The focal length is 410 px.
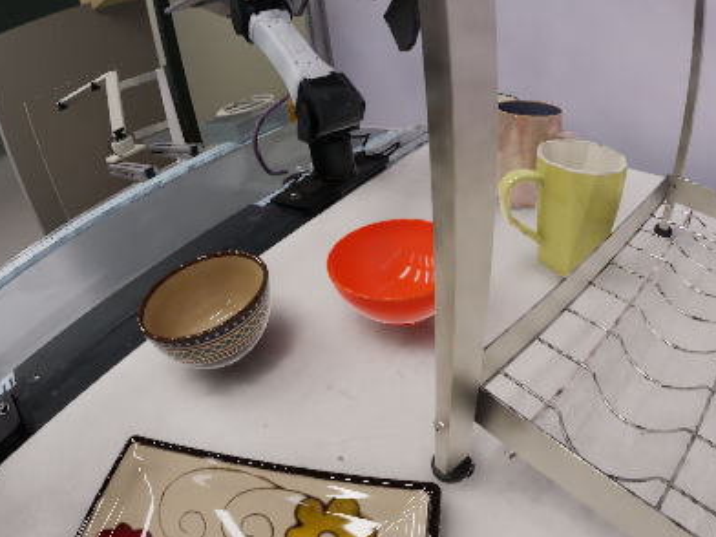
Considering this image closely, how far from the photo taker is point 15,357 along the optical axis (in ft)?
1.193

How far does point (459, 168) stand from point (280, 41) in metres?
0.545

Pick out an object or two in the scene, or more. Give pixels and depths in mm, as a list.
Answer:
- brown bowl (190, 316): 347 mm

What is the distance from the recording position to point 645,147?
56.0 centimetres

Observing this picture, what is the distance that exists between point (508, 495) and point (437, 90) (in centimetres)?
21.7

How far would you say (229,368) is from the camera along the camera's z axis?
0.318 m

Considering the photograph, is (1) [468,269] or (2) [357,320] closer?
(1) [468,269]

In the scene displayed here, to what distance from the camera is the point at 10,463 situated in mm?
239

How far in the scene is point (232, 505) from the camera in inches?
8.04

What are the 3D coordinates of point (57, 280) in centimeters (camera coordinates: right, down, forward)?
(-45.3, 1.6, 49.9)

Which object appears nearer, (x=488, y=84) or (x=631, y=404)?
(x=488, y=84)

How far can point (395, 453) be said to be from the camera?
0.778ft

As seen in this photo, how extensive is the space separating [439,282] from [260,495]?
0.169 metres

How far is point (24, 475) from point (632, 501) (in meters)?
0.414

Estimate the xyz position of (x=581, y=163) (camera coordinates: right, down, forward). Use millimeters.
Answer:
(215, -102, 344)

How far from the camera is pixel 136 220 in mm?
624

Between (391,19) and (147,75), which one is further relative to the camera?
(147,75)

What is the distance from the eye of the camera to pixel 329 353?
12.53 inches
